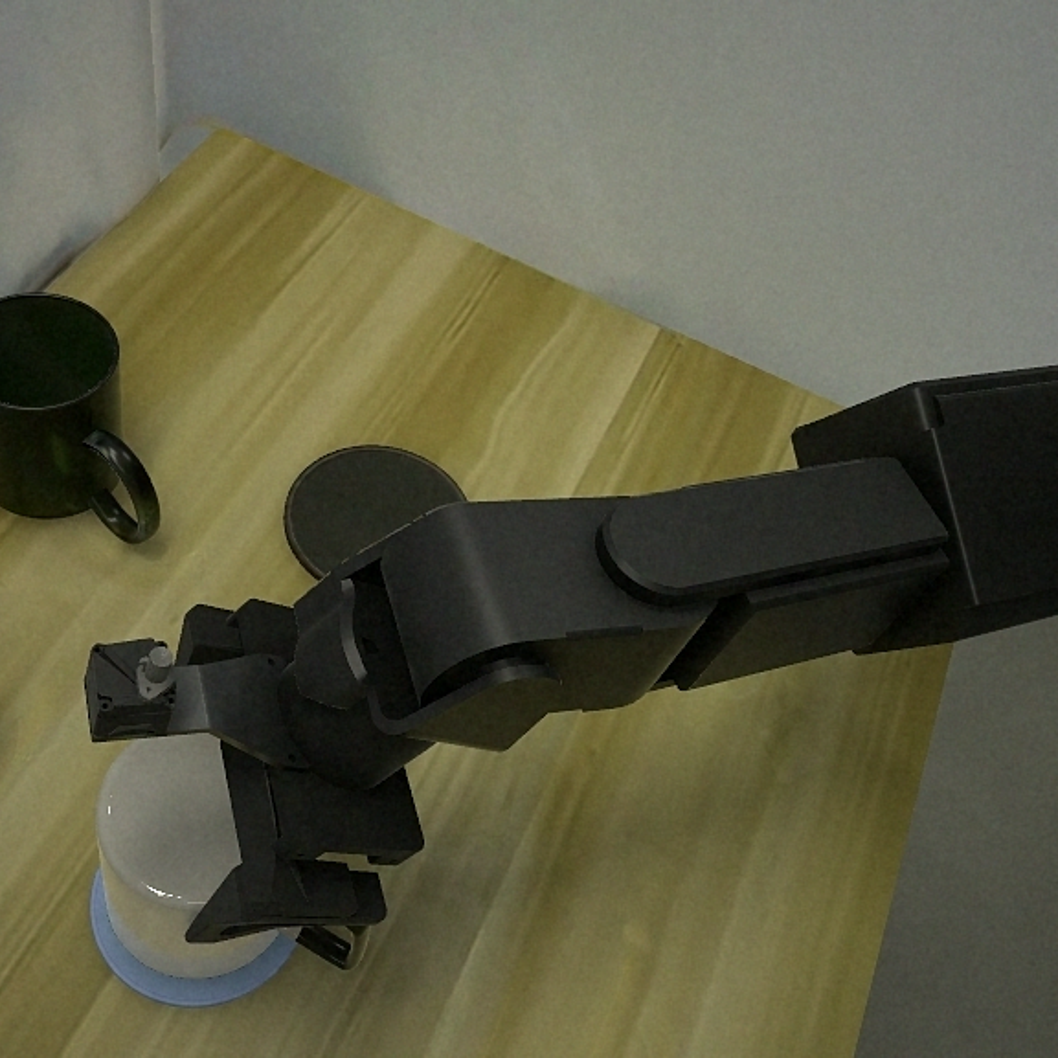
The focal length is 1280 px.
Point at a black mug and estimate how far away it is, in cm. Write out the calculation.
Pixel: (22, 353)
Edges: (18, 294), (74, 515)
Size in the image = sqrt((74 - 18)^2 + (515 - 294)^2) = 228 px
True size: about 12.1 cm
Distance from the camera = focal length * true size / size in the image = 1280 * 12.1 / 228 = 67.9 cm
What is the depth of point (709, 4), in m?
0.737
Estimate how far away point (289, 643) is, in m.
0.497
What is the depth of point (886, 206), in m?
0.776
